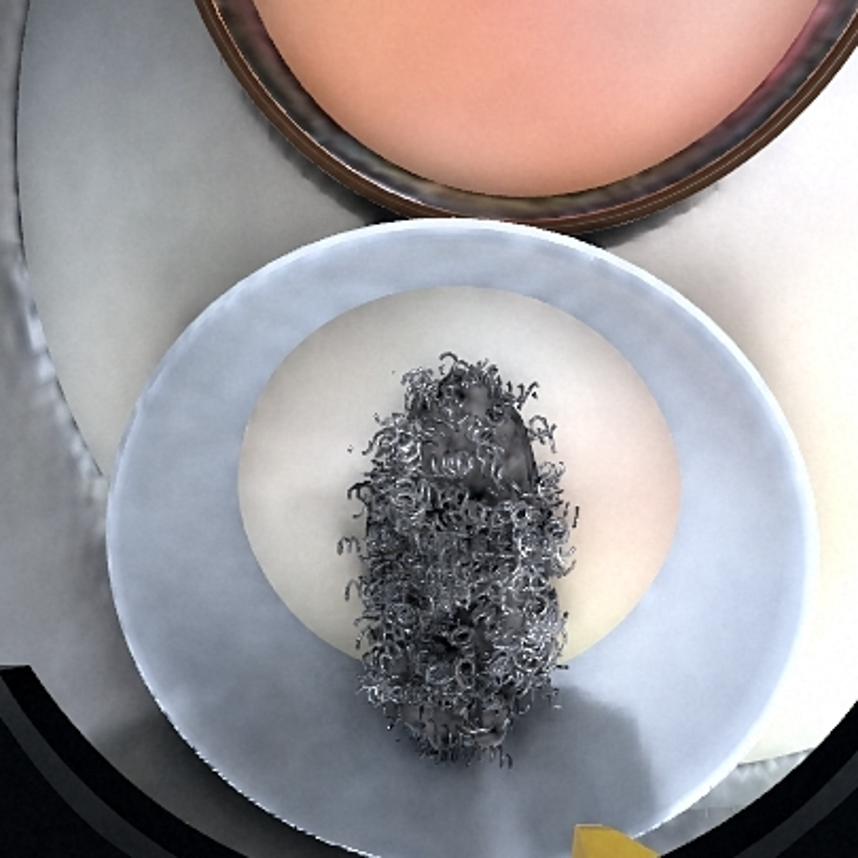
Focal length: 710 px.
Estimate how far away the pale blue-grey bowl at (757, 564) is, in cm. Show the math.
Physical span ≈ 14.1 cm
Edge pixels: (106, 545), (819, 545)
Span in the image = 819 - 106 = 713 px
Distance from the camera = focal length × physical span / span in the image = 710 × 14.1 / 713 = 14.0 cm
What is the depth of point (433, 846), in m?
0.16
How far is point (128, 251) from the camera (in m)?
0.16
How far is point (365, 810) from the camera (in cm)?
16.3
